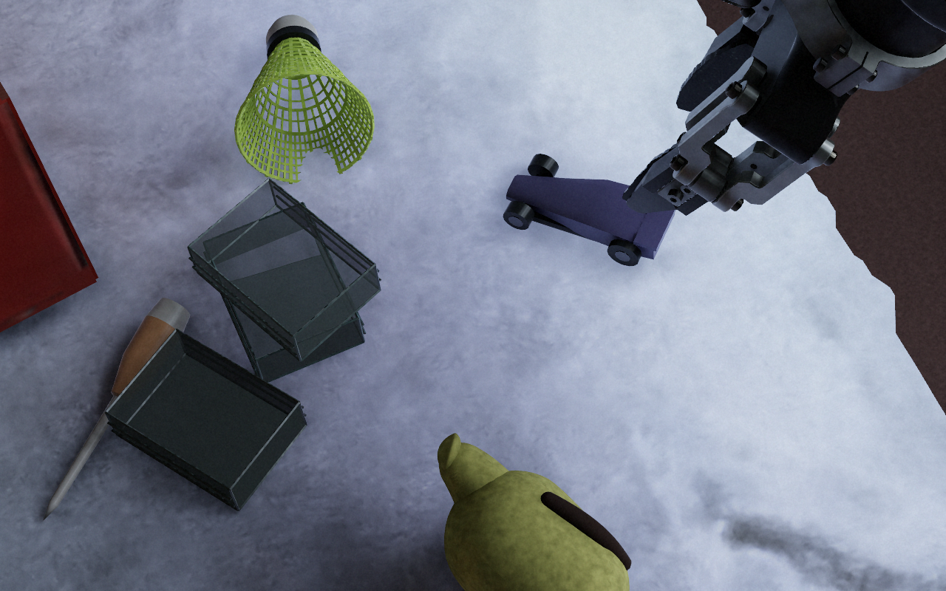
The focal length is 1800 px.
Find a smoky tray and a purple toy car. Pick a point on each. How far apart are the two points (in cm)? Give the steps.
Smoky tray: pixel (200, 411), depth ~ 72.3 cm
Purple toy car: pixel (633, 238), depth ~ 73.4 cm
Offset across the image ~ 18.8 cm
Depth offset = 73.4 - 72.3 = 1.1 cm
Straight-line distance = sqrt(offset across the image**2 + depth offset**2) = sqrt(18.8**2 + 1.1**2) = 18.8 cm
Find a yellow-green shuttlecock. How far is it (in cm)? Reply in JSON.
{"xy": [292, 33], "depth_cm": 78.9}
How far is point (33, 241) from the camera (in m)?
0.70
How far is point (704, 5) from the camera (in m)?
1.48
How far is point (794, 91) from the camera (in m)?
0.58
